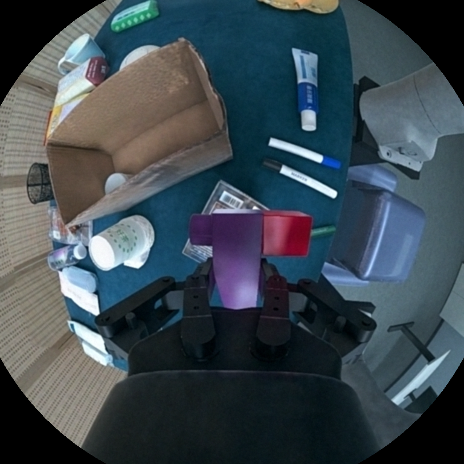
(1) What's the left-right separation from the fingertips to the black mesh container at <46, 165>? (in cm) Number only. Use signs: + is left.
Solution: 39.7
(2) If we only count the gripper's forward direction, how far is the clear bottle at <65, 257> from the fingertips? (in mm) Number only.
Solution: 125
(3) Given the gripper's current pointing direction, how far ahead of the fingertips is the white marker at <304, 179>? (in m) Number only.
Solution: 0.154
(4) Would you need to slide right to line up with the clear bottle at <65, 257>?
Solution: No
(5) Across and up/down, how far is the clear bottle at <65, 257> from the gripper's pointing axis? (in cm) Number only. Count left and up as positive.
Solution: 40.0, -6.0
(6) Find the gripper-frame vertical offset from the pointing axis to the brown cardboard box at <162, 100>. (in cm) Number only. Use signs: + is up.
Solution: 21.3
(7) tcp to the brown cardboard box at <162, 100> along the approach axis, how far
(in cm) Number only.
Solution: 10.8
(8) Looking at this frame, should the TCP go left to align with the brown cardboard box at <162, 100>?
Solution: Yes
